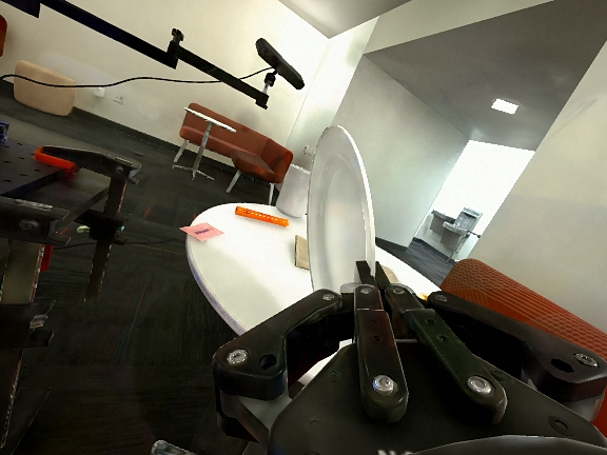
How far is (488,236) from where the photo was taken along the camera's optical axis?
1297mm

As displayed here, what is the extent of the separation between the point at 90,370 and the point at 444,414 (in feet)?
3.898

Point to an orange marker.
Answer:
[273, 220]

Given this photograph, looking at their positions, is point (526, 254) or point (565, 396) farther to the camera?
point (526, 254)

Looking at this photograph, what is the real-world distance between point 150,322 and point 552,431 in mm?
1360

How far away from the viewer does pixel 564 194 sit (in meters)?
1.057

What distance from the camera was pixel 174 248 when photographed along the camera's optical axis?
178.3cm

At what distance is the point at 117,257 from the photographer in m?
1.485

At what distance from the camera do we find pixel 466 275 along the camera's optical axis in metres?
1.071

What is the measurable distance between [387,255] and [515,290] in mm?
605

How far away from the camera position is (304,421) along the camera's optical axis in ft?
0.213

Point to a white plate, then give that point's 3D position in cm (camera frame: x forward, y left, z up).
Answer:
(352,214), at (20.7, -4.2, 1.1)

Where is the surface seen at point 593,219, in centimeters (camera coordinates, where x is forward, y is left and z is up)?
(95.4, -120.0, 3.3)

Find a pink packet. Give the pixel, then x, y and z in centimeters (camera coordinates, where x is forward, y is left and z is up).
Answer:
(198,232), at (40.6, 14.9, -0.7)

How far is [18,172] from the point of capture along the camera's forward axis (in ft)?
1.061

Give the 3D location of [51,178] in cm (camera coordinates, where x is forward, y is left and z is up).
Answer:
(35.2, 30.1, 6.0)

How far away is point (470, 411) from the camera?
61 millimetres

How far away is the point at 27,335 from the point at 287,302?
0.760 feet

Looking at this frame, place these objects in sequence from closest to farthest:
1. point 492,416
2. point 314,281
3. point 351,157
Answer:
point 492,416 → point 351,157 → point 314,281

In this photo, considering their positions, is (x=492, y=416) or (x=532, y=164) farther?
(x=532, y=164)
